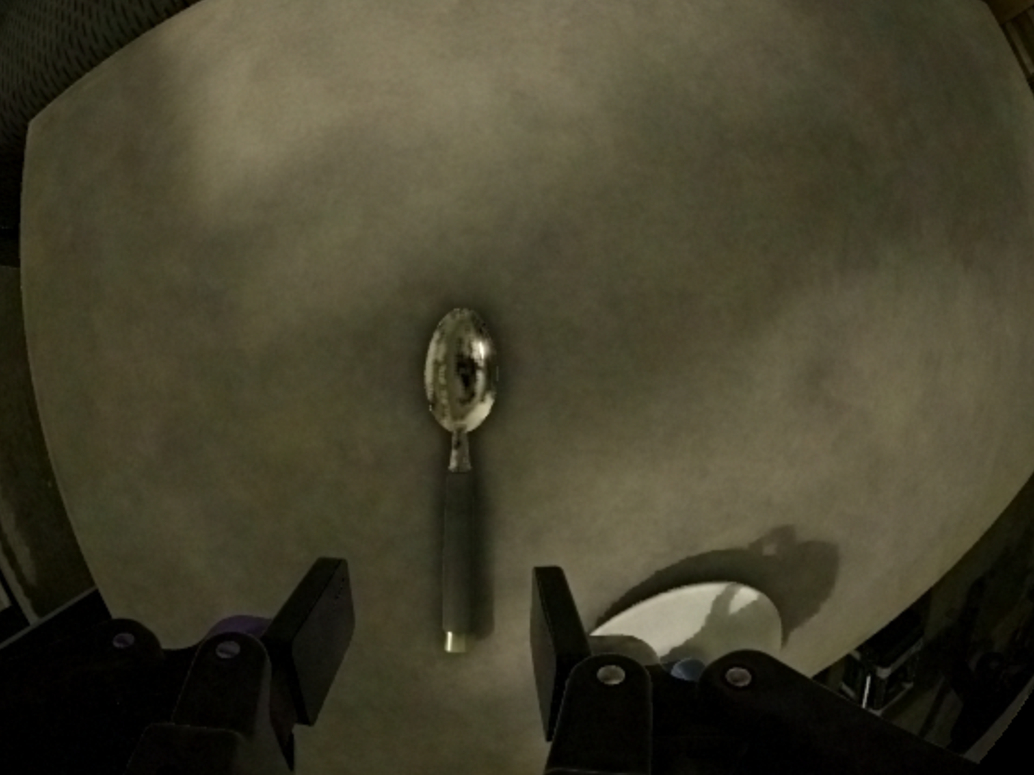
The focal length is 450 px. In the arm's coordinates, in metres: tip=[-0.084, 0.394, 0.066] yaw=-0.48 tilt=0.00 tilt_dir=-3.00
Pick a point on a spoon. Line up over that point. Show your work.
Spoon: at (467, 380)
Going straight down, the gripper lands at: (457, 488)
Error right in the image ≈ 0.004 m
Error up in the image ≈ 0.045 m
Image right, in the arm's axes = (cos(yaw), sin(yaw)) = (cos(-0.48), sin(-0.48)) = (0.887, -0.462)
Image up, in the arm's axes = (-sin(yaw), cos(yaw)) = (0.462, 0.887)
Move = error right × image right + error up × image up = 0.004 × (0.887, -0.462) + 0.045 × (0.462, 0.887) = (0.024, 0.038) m
Target = tip + move = (-0.084, 0.394) + (0.024, 0.038) = (-0.060, 0.432) m
Length of the move = √(0.024² + 0.038²) = 0.045 m
Lined up already (within 0.02 m)? 0.045 ≥ 0.02, so no
